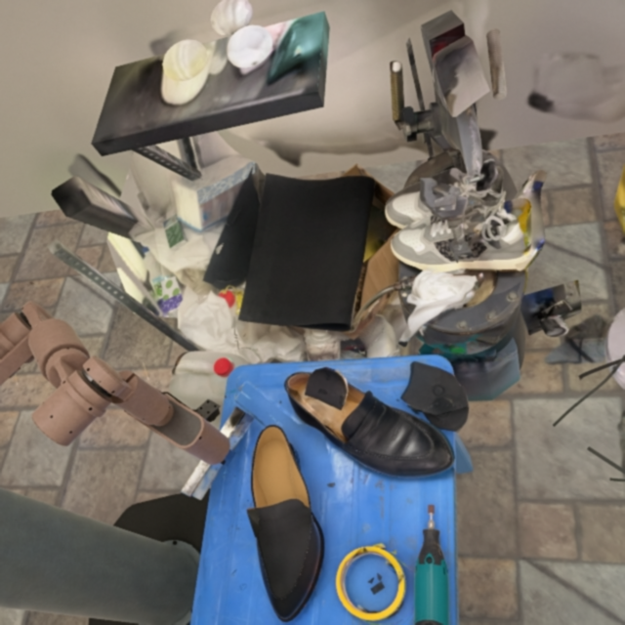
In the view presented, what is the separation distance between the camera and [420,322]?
1191mm

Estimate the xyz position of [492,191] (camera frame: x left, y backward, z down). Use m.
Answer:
(-0.350, -1.209, -0.234)

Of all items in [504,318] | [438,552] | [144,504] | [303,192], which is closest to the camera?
[438,552]

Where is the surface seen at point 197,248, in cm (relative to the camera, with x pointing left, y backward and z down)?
(31.4, -170.4, -17.5)

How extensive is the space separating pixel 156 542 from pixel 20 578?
443mm

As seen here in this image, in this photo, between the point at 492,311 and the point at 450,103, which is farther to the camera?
the point at 492,311

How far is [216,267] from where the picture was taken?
1.670m

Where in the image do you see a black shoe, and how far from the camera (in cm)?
(303, 542), 93.8 cm

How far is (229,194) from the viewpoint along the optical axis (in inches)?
66.58

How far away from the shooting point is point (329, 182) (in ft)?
4.911

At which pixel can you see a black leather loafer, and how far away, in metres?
(408, 455), 0.949 metres

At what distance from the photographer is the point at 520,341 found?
1.485 meters

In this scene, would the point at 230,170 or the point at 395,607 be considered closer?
the point at 395,607

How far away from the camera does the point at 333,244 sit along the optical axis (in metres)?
1.434

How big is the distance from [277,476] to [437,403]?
28.6 centimetres

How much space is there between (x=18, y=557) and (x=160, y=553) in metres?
0.443

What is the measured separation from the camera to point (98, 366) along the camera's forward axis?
0.759 m

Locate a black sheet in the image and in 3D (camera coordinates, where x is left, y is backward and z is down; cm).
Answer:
(329, 244), at (-3.9, -143.5, -15.7)

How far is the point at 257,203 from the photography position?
5.485 feet

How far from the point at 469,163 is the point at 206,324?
0.836 metres
